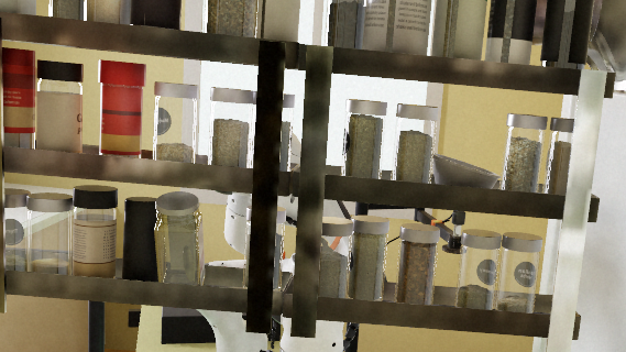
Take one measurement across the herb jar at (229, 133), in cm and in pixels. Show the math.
Real span ≈ 7.6 cm
Endpoints: (228, 165), (231, 88)
Span in the image = √((231 - 228)² + (165 - 88)²) = 77 px
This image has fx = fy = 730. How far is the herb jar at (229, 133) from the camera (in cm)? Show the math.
Depth = focal length × real span / span in the image = 730 × 7.6 / 77 = 72.1 cm
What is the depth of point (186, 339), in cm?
224.7
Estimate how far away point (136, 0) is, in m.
0.707
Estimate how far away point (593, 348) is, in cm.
116.8
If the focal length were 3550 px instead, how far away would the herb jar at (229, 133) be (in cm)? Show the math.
Depth = focal length × real span / span in the image = 3550 × 7.6 / 77 = 350.4 cm
